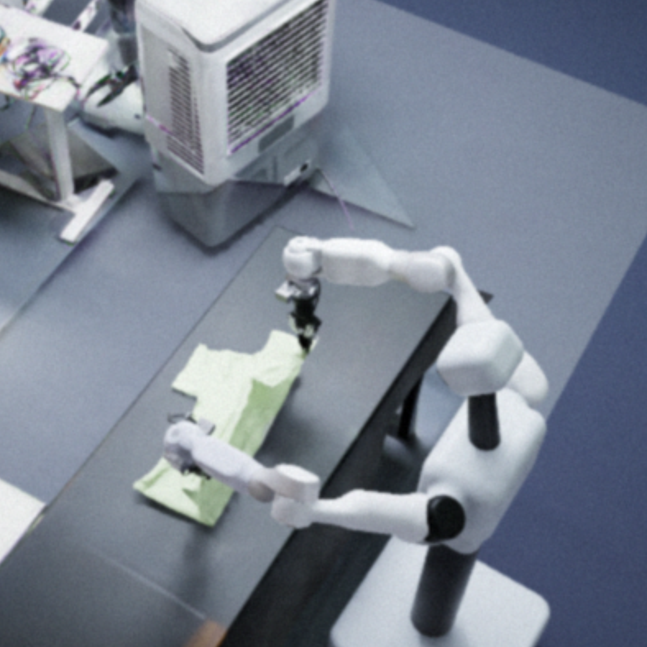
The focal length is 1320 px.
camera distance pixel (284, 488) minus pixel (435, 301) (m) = -1.1
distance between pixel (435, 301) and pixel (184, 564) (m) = 1.1
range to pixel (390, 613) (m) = 3.8
